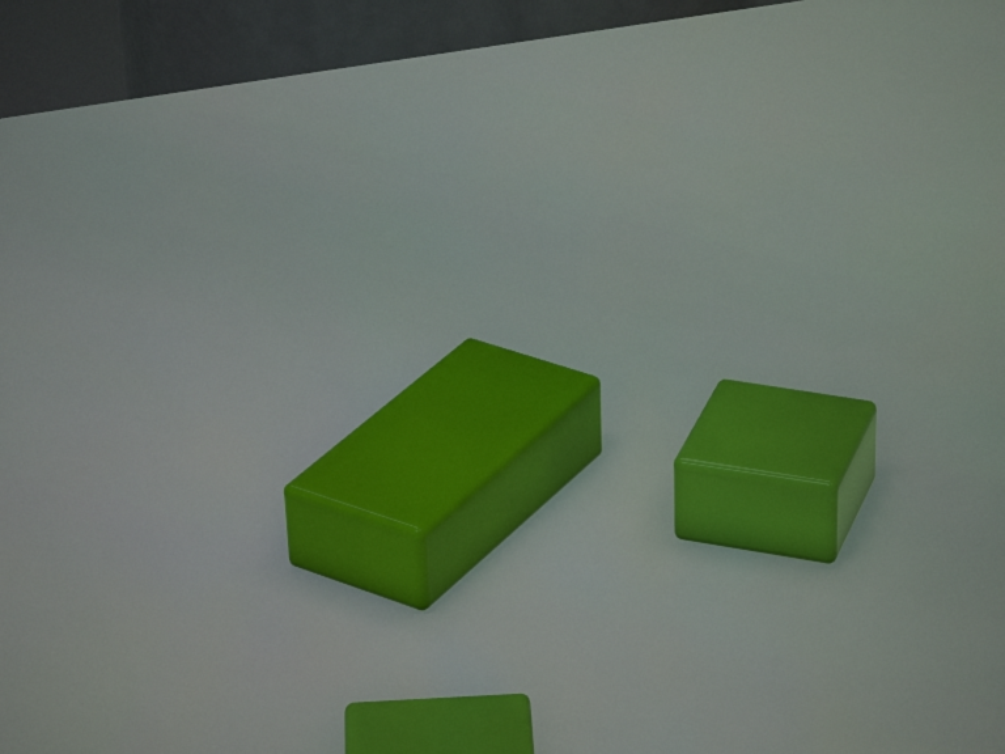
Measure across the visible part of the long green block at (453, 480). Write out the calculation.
True size ≈ 3.3 cm
Opposite edges: (385, 404), (505, 539)
Size in pixels = √((505 - 385)² + (539 - 404)²) = 181 px
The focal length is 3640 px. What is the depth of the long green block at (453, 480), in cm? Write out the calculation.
Depth = focal length × true size / size in pixels = 3640 × 3.3 / 181 = 66.4 cm
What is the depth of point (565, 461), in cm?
64.0
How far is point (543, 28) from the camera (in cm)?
93.1
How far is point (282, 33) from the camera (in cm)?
93.5
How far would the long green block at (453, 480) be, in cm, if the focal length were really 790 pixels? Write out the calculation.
Depth = focal length × true size / size in pixels = 790 × 3.3 / 181 = 14.4 cm
